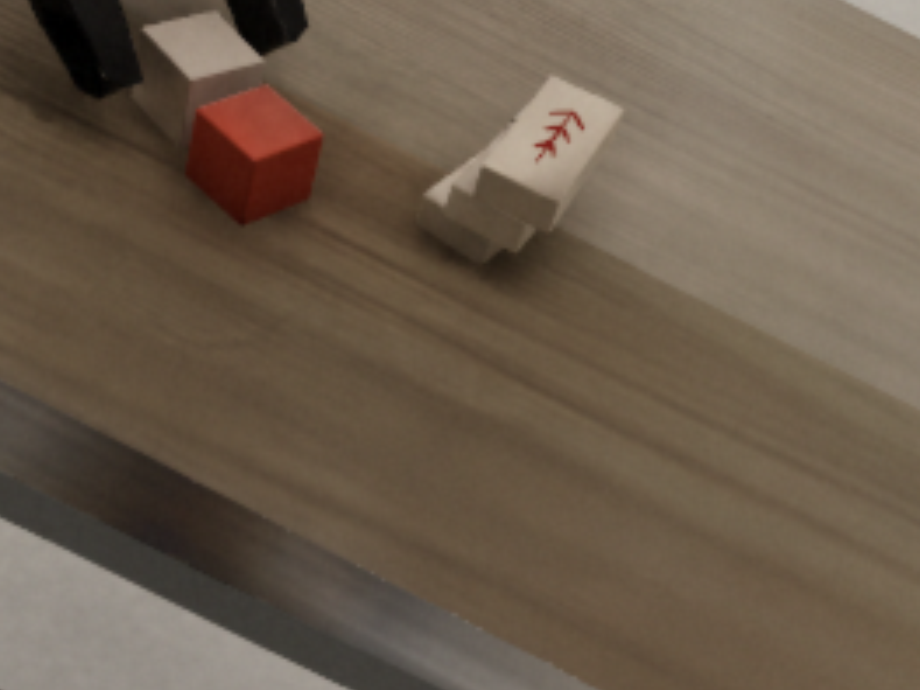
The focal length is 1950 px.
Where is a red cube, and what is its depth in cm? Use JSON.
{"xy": [253, 134], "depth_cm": 61.0}
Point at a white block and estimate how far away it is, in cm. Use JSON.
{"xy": [561, 117], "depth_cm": 64.3}
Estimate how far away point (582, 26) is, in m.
0.762
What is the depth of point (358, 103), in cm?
68.4
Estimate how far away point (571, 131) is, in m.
0.639
